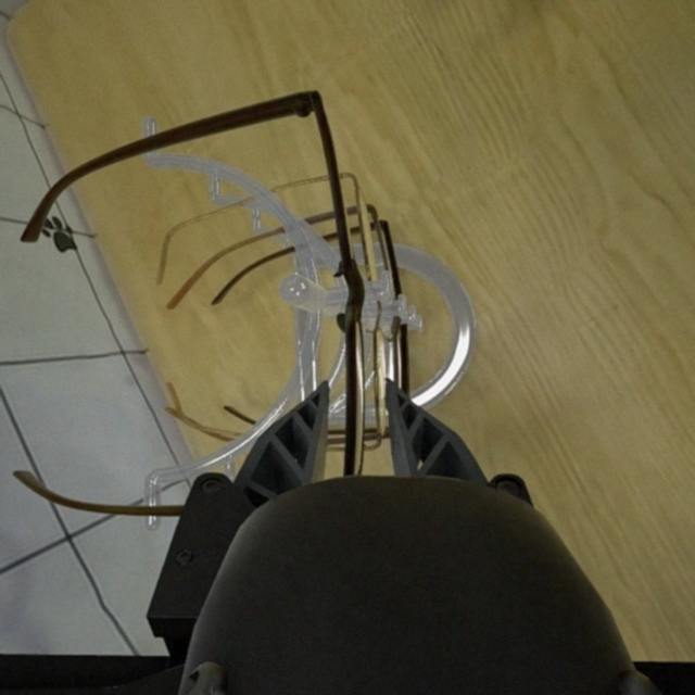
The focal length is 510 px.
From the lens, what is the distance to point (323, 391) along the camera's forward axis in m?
0.16

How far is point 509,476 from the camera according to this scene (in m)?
0.11

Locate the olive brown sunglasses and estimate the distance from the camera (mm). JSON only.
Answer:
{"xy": [353, 319], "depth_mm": 174}

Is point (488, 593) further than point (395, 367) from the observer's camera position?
No

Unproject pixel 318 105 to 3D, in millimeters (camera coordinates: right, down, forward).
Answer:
(-10, -86, 183)

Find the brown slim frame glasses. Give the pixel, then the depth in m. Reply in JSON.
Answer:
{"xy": [274, 232], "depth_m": 0.313}

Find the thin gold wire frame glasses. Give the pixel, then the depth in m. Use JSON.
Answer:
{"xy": [379, 354], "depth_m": 0.244}

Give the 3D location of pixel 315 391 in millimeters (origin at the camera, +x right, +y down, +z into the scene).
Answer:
(-10, 14, 159)

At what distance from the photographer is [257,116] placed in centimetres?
19.2

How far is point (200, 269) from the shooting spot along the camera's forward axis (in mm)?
319

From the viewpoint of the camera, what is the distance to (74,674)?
3.36 inches

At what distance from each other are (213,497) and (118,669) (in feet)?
0.10

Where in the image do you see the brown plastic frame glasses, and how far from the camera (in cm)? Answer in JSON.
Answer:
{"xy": [219, 299], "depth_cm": 39.6}

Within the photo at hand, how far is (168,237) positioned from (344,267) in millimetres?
127

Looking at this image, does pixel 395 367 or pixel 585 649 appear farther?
pixel 395 367

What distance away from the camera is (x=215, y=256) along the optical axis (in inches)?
12.48

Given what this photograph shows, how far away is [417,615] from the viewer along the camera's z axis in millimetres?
27

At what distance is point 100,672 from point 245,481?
4.4cm

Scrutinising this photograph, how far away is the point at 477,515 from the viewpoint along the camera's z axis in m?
0.04

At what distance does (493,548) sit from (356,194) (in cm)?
22.7

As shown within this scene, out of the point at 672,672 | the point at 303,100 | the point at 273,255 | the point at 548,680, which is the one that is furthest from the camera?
the point at 273,255

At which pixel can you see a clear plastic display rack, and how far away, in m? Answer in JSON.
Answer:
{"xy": [306, 262], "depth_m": 0.194}
